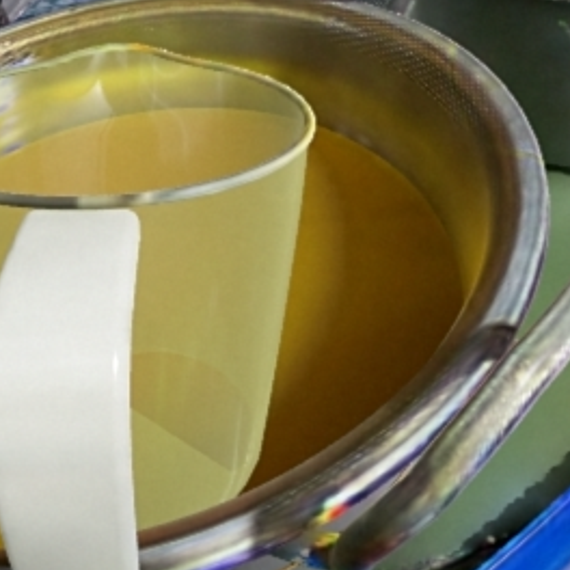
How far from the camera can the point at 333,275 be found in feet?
0.809

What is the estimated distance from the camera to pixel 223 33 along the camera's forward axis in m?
0.303

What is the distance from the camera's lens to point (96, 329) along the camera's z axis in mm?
85

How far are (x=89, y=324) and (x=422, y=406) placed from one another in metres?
0.073

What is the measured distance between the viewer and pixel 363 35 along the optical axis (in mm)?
265

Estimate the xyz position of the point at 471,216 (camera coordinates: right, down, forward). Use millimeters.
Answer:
(60, -21, 223)

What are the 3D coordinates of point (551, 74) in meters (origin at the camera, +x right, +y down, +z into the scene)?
(0.139, -0.104, 0.337)

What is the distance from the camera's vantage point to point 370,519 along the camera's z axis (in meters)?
0.097

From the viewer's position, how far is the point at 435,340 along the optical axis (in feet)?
0.731

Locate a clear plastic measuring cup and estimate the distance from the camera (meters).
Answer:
[124,391], 0.083 meters

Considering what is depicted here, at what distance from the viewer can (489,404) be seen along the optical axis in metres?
0.092

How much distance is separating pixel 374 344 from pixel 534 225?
0.074 metres

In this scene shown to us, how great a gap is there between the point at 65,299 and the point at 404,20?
21.0 centimetres

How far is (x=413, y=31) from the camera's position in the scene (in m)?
0.250
